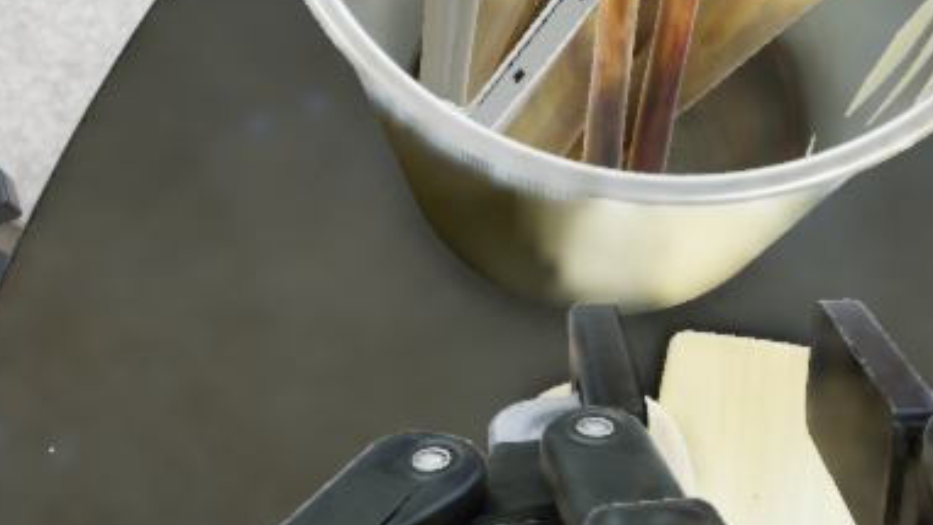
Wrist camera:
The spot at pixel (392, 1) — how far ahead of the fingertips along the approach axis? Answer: approx. 16.3 cm
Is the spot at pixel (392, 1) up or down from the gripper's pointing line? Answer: up
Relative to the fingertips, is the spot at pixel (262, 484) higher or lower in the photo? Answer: lower
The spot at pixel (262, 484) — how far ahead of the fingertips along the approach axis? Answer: approx. 13.0 cm
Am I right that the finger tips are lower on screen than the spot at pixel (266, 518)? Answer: no
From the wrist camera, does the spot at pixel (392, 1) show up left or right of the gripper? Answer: left
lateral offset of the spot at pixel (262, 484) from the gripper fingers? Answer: 10.2 cm left
